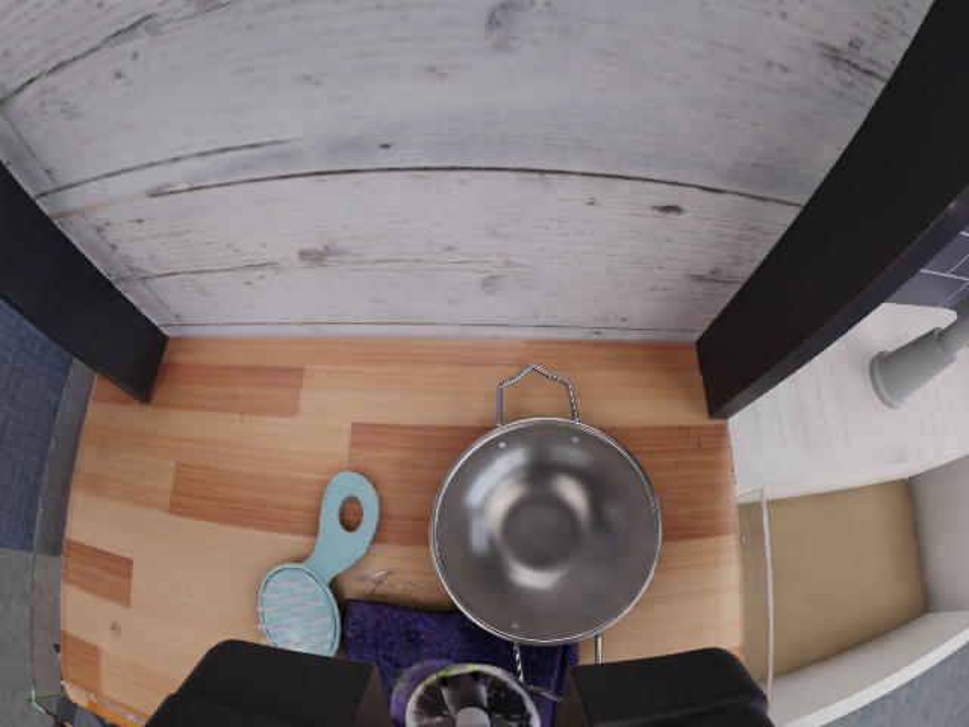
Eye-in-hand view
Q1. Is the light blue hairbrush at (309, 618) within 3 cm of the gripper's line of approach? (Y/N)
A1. N

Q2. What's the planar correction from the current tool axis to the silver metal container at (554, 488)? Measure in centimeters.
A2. It's 3.8 cm to the right and 4.8 cm up in the gripper's frame.

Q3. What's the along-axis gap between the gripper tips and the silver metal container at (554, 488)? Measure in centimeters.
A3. Around 10.2 cm forward.

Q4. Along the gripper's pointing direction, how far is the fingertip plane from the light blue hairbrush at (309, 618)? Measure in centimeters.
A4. I'd say 6.1 cm.

